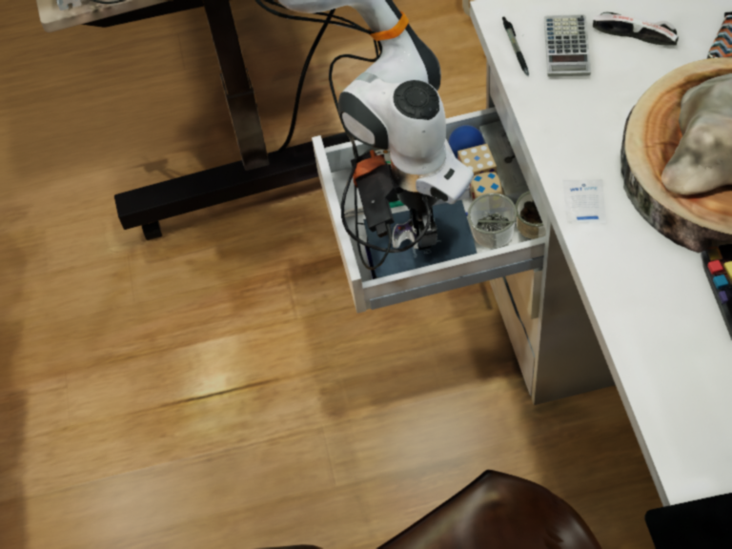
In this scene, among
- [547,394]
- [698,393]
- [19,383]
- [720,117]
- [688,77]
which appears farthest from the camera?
[19,383]

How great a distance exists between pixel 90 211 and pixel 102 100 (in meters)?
0.362

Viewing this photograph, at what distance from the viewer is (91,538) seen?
2.255 meters

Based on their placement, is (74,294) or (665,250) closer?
(665,250)

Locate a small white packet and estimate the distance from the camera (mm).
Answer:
[579, 205], 1689 mm

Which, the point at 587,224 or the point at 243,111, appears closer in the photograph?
the point at 587,224

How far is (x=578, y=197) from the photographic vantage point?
5.567 ft

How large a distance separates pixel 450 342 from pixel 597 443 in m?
0.382

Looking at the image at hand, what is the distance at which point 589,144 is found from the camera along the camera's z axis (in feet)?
5.762

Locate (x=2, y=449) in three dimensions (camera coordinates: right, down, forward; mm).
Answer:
(-772, 371, 2383)

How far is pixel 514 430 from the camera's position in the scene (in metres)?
2.314

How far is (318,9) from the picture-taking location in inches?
63.97

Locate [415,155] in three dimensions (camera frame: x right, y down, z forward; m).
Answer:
(0.074, -0.179, 1.696)

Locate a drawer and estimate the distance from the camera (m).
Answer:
[504,294], 2.359 m

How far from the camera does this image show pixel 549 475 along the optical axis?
225.4 cm

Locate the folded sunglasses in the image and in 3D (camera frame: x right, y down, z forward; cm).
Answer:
(601, 21), at (39.8, -42.7, 189.2)

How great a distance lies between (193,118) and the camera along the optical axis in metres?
2.867

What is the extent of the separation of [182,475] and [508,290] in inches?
30.47

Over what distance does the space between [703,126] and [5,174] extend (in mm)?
1843

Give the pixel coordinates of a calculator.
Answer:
[573, 37]

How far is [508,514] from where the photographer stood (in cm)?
169.8
